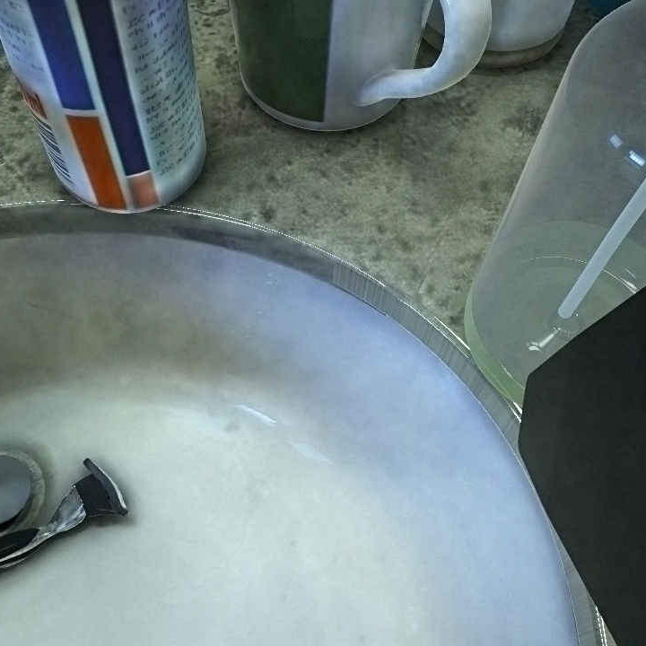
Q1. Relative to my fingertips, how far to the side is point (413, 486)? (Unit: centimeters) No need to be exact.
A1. Right by 6 cm.

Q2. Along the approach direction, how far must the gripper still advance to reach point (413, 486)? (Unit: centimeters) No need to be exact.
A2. Around 19 cm.

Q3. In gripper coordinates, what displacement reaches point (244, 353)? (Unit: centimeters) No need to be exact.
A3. Left by 2 cm / down by 12 cm / forward by 25 cm.

